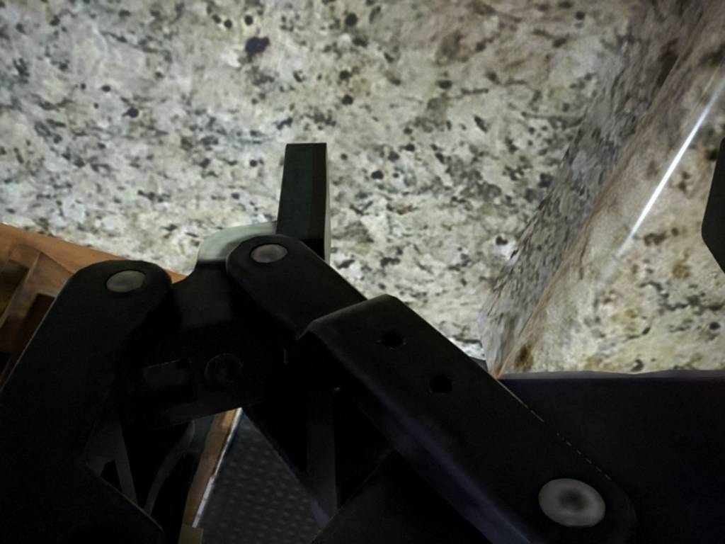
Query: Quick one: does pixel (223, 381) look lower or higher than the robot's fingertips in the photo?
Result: Lower.
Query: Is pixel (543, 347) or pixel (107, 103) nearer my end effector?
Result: Pixel (543, 347).
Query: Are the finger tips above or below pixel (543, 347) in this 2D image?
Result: Above.
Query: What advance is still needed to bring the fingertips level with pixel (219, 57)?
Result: Approx. 231 millimeters.
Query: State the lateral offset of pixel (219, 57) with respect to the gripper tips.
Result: 92 millimeters to the left.
